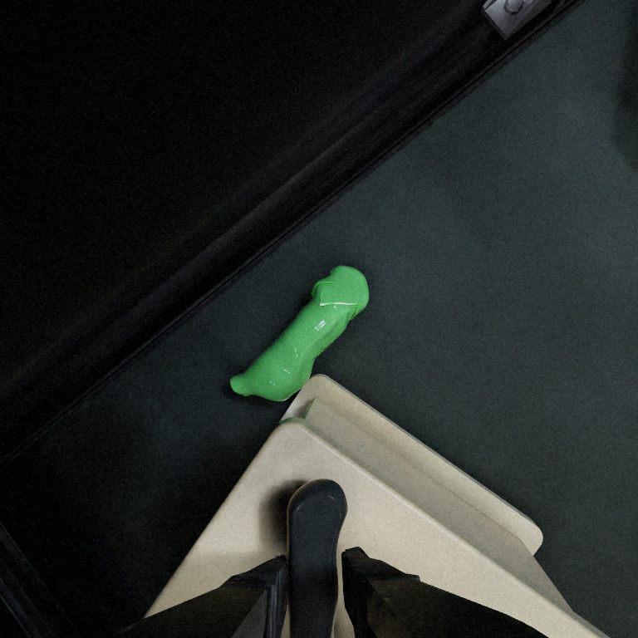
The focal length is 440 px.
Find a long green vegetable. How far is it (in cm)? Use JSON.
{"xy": [301, 334], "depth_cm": 22.3}
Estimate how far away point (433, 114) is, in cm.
24.1
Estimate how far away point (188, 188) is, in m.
0.183
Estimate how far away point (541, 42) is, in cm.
24.1
